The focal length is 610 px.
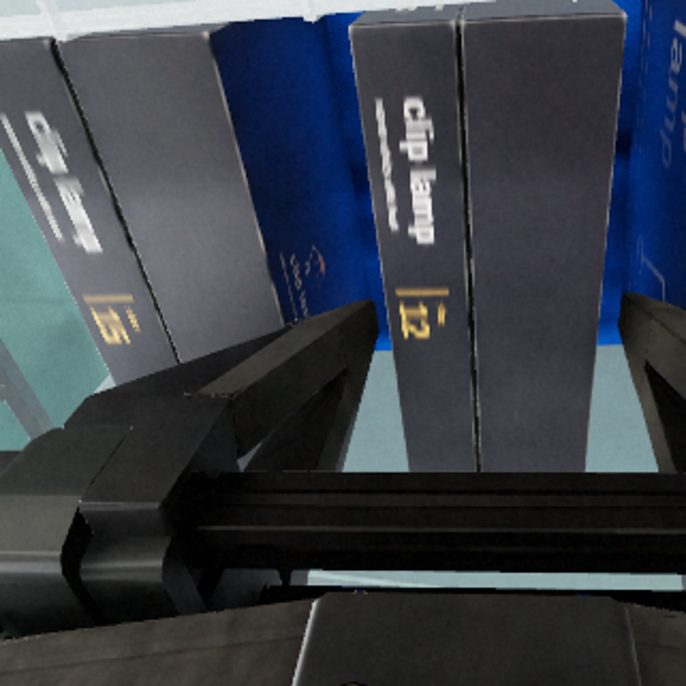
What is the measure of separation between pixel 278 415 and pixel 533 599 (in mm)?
68

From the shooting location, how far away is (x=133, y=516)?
0.285 ft

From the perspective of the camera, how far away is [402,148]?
0.398 ft

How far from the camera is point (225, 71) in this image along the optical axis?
0.124m

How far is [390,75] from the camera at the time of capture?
113mm

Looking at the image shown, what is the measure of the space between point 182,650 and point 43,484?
1.42 inches

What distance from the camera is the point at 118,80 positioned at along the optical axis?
12.6 cm

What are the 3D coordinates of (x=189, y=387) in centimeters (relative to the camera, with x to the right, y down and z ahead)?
(-2.2, 0.5, 10.5)

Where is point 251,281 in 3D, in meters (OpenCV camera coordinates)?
(-0.018, -0.017, 0.151)

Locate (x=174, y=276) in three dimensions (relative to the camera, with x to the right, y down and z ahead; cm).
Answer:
(-3.6, -1.8, 15.5)

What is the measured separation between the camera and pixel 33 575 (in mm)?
88

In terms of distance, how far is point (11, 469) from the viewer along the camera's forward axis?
0.315 ft

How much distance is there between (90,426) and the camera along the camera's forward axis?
10.0 cm

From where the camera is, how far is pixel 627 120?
0.184 metres
